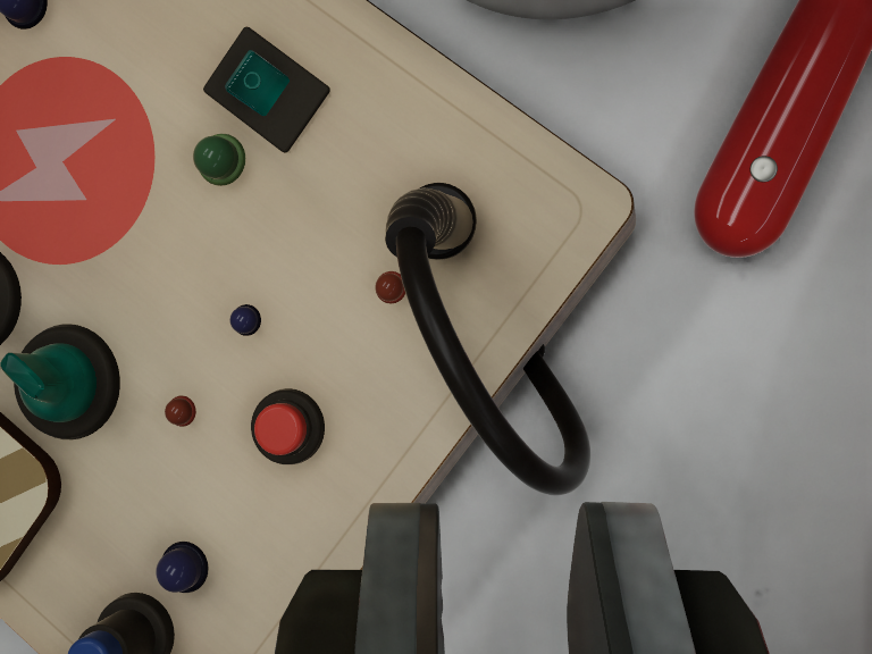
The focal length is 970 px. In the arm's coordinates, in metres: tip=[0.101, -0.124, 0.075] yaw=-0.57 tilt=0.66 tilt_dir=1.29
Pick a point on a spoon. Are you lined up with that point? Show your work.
Spoon: pixel (794, 137)
Where the gripper would land if it went straight down: (555, 484)
Gap right in the image ~ 0.040 m
Gap up in the image ~ 0.058 m
Image right, in the arm's axes = (cos(yaw), sin(yaw)) = (cos(-0.57), sin(-0.57)) = (0.842, -0.540)
Image up, in the arm's axes = (-sin(yaw), cos(yaw)) = (0.540, 0.842)
Move = gap right * image right + gap up * image up = 0.040 * (0.842, -0.540) + 0.058 * (0.540, 0.842) = (0.065, 0.027) m
Target = tip + move = (0.101, -0.124) + (0.065, 0.027) = (0.166, -0.097) m
Distance to move = sqrt(0.065**2 + 0.027**2) = 0.070 m
Lined up (within 0.02 m)? 0.070 >= 0.02, so no
